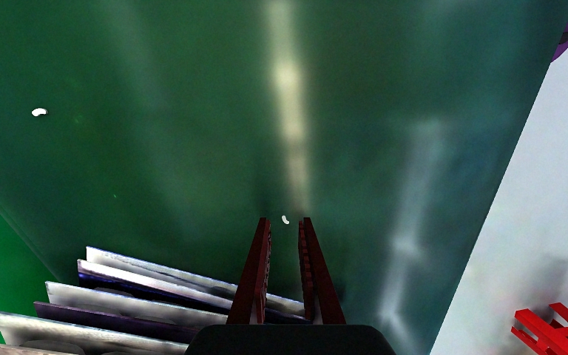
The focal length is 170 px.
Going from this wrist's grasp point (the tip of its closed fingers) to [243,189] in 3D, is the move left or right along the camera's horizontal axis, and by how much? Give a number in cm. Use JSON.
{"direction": "left", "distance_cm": 2.8}

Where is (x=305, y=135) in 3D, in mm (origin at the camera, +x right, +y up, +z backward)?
(13, 25, -101)

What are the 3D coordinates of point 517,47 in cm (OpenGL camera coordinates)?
(11.9, 6.6, -8.5)

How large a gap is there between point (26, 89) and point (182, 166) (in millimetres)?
86

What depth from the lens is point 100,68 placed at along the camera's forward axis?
8.7 centimetres

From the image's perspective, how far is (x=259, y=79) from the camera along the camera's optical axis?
0.294 ft

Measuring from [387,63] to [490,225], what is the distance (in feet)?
5.49

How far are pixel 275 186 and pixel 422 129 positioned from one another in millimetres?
96

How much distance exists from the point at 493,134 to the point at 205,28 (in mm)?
173

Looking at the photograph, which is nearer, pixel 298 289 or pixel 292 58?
pixel 292 58

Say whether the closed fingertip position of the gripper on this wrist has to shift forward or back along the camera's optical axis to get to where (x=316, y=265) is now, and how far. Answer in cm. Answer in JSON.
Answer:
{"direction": "back", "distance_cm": 3.5}

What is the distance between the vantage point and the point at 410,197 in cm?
11.7

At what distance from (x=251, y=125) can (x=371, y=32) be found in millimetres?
76

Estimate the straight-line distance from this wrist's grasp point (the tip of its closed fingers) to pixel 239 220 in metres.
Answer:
0.04

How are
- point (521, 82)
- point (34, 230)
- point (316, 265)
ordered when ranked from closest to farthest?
point (316, 265)
point (521, 82)
point (34, 230)

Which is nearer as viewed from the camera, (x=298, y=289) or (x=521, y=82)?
(x=521, y=82)

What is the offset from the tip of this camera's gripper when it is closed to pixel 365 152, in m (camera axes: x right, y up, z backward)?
(0.051, 0.050, 0.000)

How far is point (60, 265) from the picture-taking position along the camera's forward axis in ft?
0.46

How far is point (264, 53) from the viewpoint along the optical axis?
85 mm

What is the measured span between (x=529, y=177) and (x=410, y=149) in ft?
5.22

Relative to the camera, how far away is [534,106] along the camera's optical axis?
0.82 metres

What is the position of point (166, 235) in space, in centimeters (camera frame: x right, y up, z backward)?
(-9.0, -4.4, -12.8)

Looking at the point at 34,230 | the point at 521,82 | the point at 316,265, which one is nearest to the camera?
the point at 316,265

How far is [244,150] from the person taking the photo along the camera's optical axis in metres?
0.10

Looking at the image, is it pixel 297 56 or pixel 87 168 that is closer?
pixel 297 56

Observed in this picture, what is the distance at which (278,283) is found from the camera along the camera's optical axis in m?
0.15

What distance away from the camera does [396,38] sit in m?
0.08
